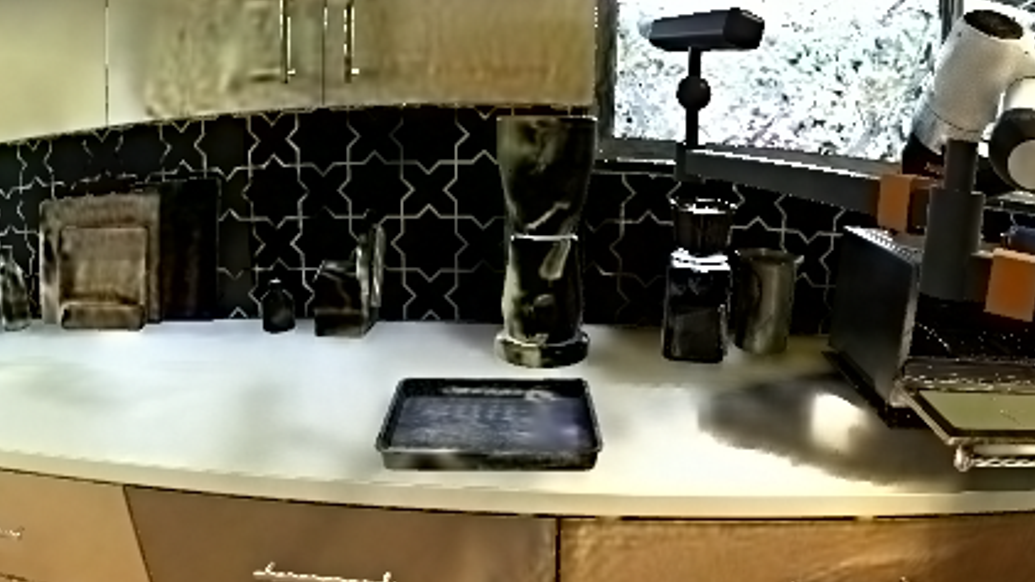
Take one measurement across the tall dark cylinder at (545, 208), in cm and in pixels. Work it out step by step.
Physical span ~ 41.3 cm
Edge pixels: (544, 367), (547, 115)
Span in pixels = sqrt((547 - 544)**2 + (367 - 115)**2) = 252 px
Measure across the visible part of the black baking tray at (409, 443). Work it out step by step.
Physical span ~ 28.7 cm
Edge pixels: (381, 424), (599, 424)
Span in pixels = 599 - 381 = 218 px
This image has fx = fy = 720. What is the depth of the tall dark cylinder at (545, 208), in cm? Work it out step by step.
Depth = focal length * physical span / span in pixels = 720 * 41.3 / 252 = 118.0 cm
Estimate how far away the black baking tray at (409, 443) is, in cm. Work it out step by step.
Depth = focal length * physical span / span in pixels = 720 * 28.7 / 218 = 94.8 cm
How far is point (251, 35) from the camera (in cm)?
90.4
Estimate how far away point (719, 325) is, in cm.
122.7
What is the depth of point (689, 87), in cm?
56.4
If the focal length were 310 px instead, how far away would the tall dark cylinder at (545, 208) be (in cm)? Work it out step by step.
Depth = focal length * physical span / span in pixels = 310 * 41.3 / 252 = 50.8 cm
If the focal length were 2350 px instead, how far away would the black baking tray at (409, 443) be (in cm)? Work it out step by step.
Depth = focal length * physical span / span in pixels = 2350 * 28.7 / 218 = 309.4 cm
